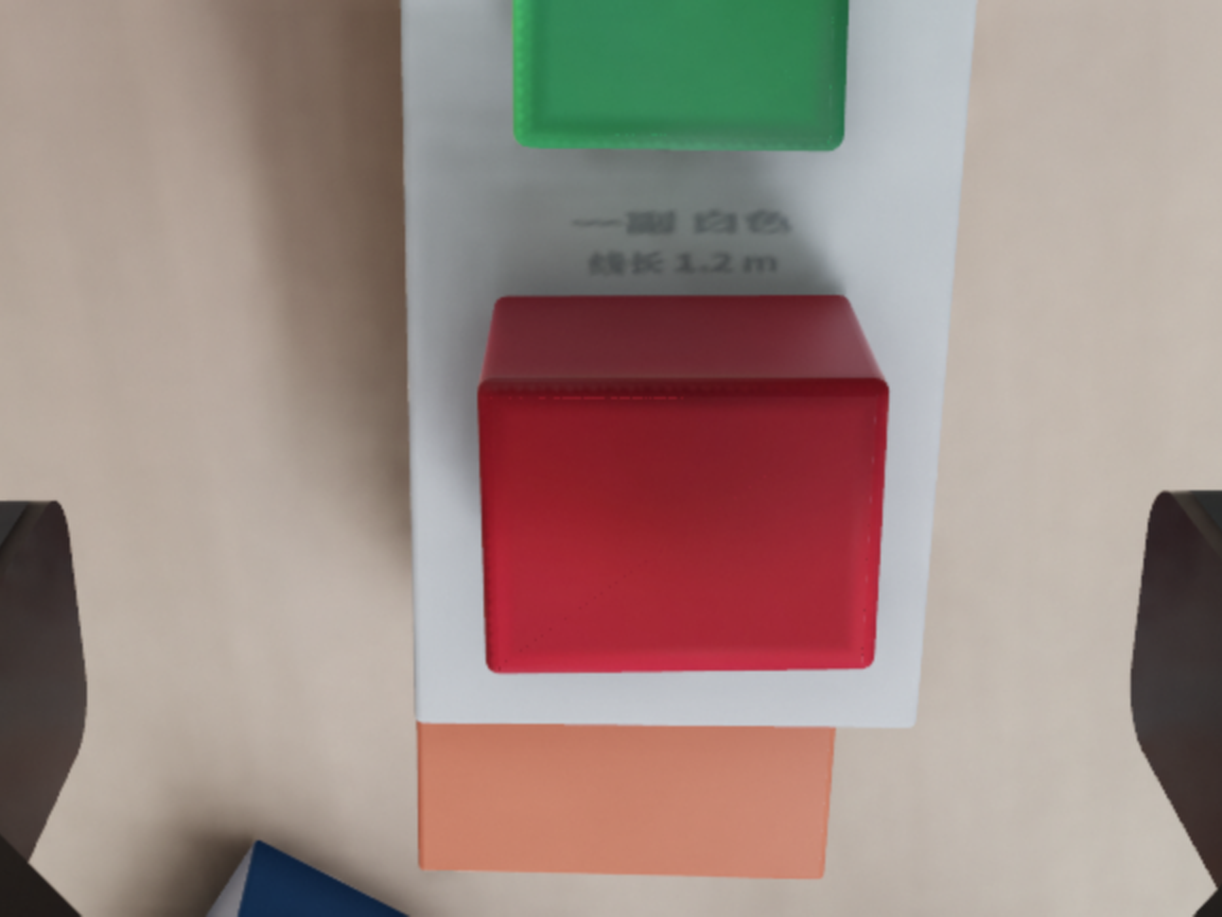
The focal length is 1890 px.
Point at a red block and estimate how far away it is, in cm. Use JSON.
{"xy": [737, 510], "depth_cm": 18.0}
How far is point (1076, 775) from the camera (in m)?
0.359
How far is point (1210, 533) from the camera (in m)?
0.135
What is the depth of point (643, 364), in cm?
18.1
